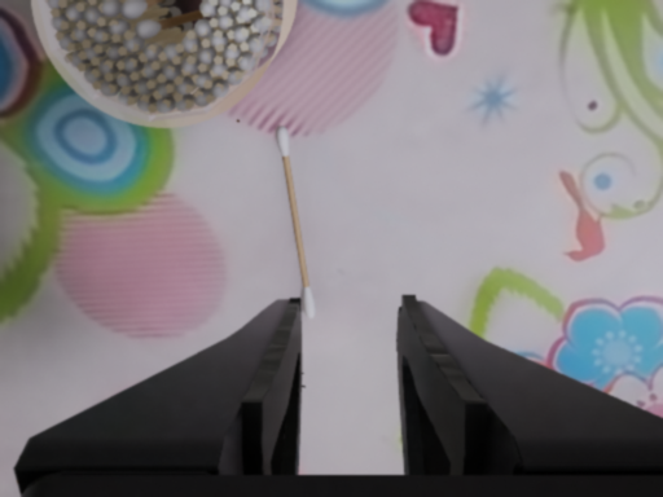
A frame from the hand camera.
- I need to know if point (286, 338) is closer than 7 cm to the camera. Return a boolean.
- false
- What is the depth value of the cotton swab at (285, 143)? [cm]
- 24.5 cm
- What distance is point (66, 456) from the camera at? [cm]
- 7.9 cm
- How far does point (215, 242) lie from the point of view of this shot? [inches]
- 10.2 in
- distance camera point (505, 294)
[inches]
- 10.4 in
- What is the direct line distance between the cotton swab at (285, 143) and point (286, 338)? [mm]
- 135 mm
